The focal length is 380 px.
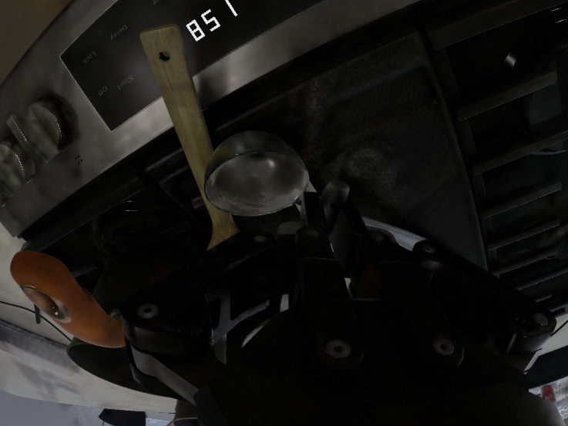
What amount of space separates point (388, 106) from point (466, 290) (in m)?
0.168

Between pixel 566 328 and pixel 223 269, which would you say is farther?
pixel 566 328

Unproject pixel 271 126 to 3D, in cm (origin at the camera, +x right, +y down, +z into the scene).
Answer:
(-0.8, -6.0, 25.8)

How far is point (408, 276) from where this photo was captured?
0.104 meters

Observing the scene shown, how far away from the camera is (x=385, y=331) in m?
0.091

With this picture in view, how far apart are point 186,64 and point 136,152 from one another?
0.392 ft

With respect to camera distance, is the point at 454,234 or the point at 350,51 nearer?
the point at 350,51

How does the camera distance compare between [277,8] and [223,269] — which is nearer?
[223,269]

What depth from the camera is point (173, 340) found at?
0.263 ft

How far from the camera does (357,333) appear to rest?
80 mm

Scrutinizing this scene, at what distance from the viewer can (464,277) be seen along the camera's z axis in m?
0.114

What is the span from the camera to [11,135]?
0.302 metres

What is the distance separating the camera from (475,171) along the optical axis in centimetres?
27.4

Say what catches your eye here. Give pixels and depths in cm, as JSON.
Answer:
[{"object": "range knob", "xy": [1, 160], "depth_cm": 29.4}, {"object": "silver ladle", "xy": [250, 188], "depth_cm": 27.9}, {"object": "wooden spatula", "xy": [174, 84], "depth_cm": 22.1}]

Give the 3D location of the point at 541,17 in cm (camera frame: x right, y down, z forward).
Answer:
(20.6, -15.3, 22.0)

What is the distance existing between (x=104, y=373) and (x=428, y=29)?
455 mm

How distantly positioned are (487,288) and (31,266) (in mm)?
168

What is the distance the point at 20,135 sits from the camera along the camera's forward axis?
0.251 meters
